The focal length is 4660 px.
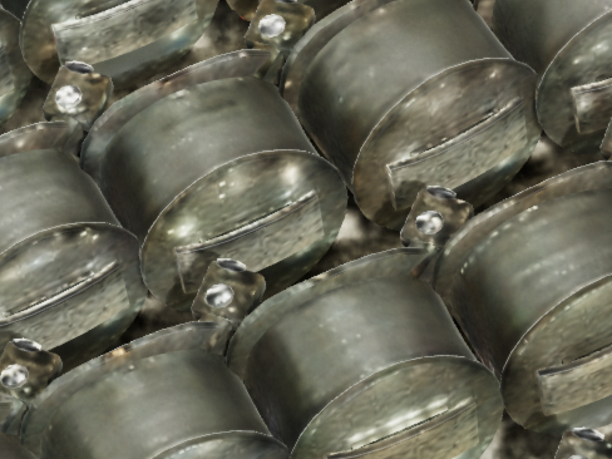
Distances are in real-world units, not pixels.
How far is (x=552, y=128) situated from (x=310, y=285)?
0.177ft

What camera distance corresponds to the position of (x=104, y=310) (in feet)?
2.148

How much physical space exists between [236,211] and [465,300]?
37 millimetres

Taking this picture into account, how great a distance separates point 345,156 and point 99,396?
0.183 ft

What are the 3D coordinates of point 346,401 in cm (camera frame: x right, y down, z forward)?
(0.5, 2.3, 61.5)

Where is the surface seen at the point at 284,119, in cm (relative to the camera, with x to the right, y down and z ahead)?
(-0.3, -1.5, 65.5)

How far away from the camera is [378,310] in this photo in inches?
24.64

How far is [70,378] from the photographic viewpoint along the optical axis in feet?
2.044

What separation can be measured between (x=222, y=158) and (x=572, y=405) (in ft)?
0.198

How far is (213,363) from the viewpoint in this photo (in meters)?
0.630

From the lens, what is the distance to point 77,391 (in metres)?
0.625

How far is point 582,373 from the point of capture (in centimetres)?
62.5

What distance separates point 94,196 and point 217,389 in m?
0.043

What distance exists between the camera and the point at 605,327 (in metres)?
0.624

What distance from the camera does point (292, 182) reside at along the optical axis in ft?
2.131

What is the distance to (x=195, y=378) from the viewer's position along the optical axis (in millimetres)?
625

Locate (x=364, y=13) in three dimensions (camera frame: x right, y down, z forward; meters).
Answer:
(0.008, -0.030, 0.657)
